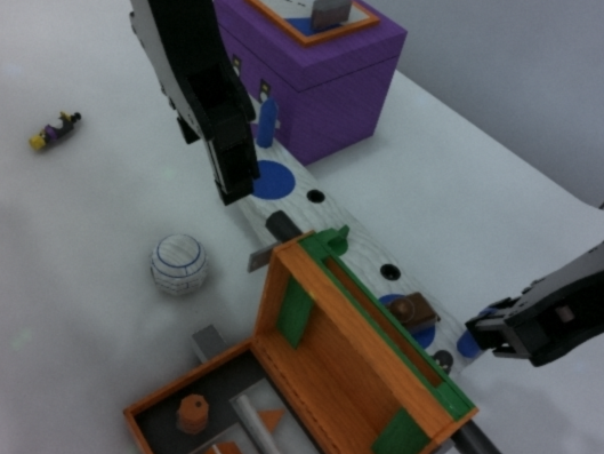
Input: Which is the more faraway one, the surface at (314, 58) or the case at (346, 369)?
A. the case at (346, 369) B. the surface at (314, 58)
Output: B
Input: the depth at the igloo at (177, 260)?
A. 635 millimeters B. 202 millimeters C. 1126 millimeters D. 358 millimeters
Output: D
Input: Would the orange octagonal block at (196, 412) be farther from the viewpoint than the map at (291, 12)?
A. No B. Yes
Output: A
Input: camera to the seal at (328, 15) distance pls
A. 405 millimeters B. 609 millimeters
Output: A
Input: How far off is the surface at (427, 61) from whoever took this picture?
A. 611 millimeters B. 2804 millimeters C. 1309 millimeters D. 6007 millimeters
Output: A
